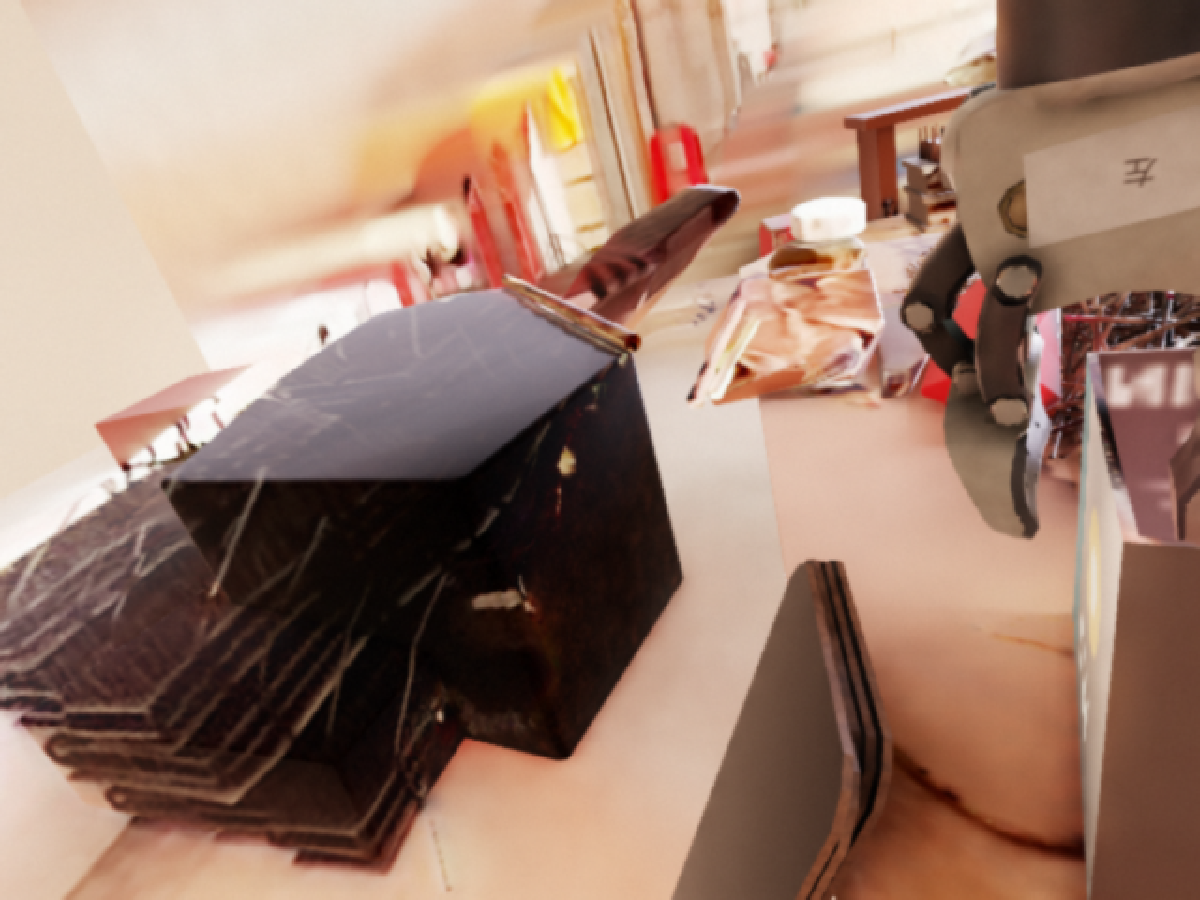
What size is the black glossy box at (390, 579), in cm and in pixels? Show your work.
Actual size ≈ 94.5 cm
Edges: (229, 834), (558, 316)
Apparent size = √((558 − 229)² + (834 − 316)²) = 614 px
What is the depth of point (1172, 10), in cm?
11.4
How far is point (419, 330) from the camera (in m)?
1.534
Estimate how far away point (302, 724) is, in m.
0.814
